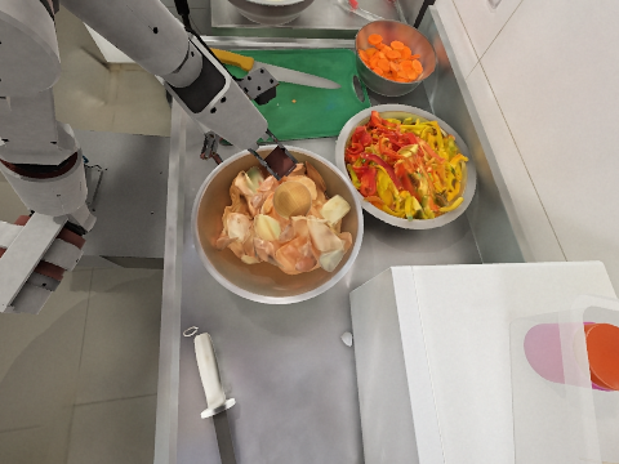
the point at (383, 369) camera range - 0.410 m
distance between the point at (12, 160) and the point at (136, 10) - 0.141 m
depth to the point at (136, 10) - 0.161 m
